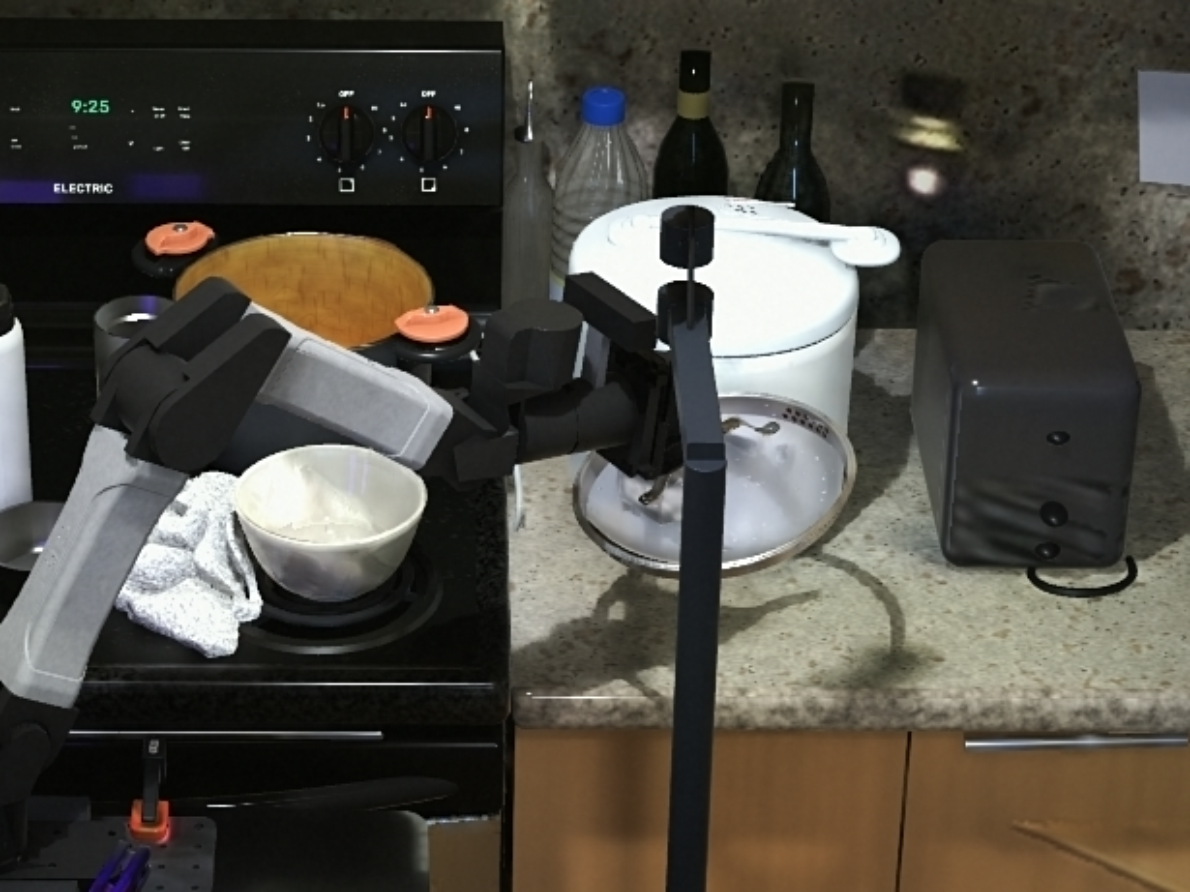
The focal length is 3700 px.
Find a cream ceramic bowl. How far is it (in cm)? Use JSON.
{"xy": [302, 542], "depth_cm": 291.6}
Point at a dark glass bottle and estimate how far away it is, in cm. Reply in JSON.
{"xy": [695, 167], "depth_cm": 335.5}
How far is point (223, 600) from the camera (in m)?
2.986
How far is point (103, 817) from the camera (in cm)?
277.7
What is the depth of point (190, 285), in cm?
321.0
